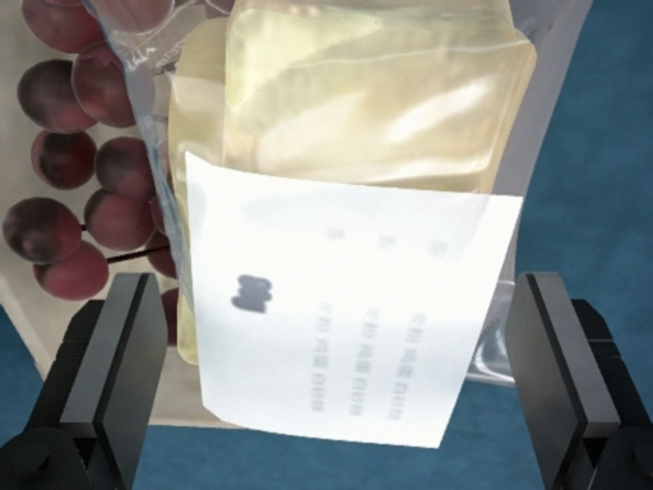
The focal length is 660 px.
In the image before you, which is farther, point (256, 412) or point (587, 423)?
point (256, 412)

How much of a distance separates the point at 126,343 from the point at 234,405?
0.042 m

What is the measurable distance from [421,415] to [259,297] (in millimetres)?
52

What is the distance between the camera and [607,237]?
0.224 meters

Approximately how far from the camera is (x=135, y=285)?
12.5 centimetres

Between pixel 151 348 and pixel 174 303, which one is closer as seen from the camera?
pixel 151 348

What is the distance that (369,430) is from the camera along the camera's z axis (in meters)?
0.152

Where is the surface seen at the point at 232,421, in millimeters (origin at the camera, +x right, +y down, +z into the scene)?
(-22, 41, 154)

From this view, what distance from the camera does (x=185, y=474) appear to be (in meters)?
0.349

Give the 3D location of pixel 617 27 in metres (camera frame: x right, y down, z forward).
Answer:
(0.080, -0.059, 0.180)

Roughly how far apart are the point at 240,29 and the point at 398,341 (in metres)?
0.065

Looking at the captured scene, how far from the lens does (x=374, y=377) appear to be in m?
0.136

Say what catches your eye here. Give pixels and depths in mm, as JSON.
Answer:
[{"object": "dark red grapes", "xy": [77, 86], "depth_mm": 140}]

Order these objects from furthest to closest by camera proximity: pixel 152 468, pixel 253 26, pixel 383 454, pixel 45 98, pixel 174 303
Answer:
pixel 152 468
pixel 383 454
pixel 174 303
pixel 45 98
pixel 253 26

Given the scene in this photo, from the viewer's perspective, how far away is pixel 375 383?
137 mm

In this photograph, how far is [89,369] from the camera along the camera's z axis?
0.109 meters

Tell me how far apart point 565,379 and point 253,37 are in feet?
0.239

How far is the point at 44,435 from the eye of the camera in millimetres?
98
